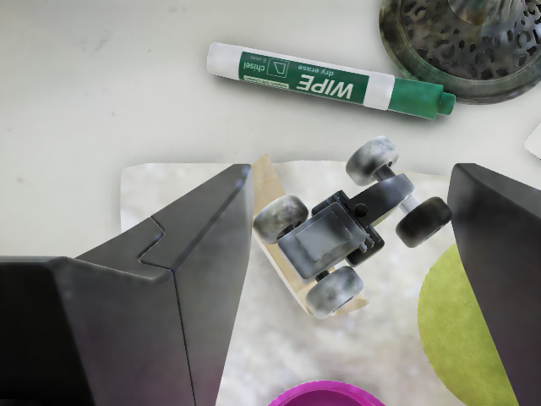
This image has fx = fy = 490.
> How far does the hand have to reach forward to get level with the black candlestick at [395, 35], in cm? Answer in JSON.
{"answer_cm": 16.8}
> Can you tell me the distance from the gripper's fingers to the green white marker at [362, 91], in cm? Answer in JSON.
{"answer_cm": 13.7}
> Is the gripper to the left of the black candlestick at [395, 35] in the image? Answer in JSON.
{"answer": true}
